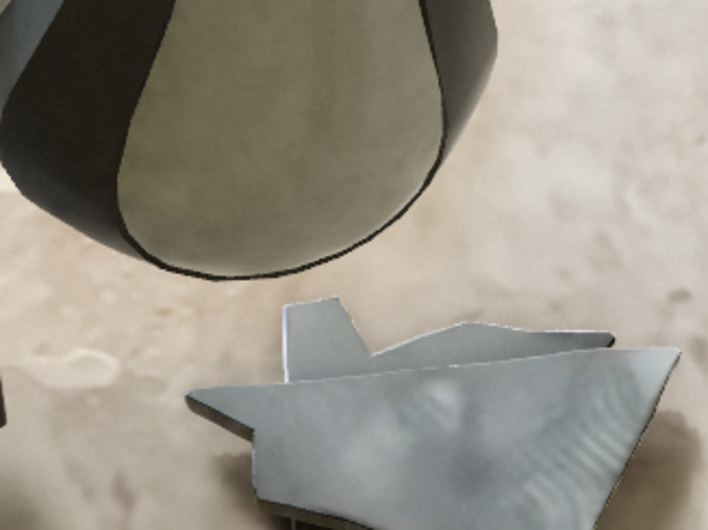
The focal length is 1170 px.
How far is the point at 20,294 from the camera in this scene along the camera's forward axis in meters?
0.561

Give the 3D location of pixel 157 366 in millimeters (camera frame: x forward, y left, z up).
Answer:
(548, 92, -47)

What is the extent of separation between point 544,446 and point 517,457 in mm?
13

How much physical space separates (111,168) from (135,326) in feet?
1.169

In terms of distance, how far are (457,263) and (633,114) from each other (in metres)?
0.132

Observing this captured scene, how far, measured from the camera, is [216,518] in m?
0.519

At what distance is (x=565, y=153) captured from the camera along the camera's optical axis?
60.7 centimetres

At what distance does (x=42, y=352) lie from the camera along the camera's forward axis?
54.9 cm

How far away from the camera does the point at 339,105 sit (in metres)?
0.205

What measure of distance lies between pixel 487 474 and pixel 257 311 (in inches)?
5.55

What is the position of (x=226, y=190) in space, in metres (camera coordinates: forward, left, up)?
(0.212, 0.023, 0.013)

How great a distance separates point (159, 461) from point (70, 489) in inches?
1.59

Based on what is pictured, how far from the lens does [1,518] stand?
0.516 meters

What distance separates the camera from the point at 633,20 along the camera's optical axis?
645 mm

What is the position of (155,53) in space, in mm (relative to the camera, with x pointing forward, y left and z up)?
(192, 32, 34)

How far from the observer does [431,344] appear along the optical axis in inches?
21.25

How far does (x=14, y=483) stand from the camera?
1.714ft
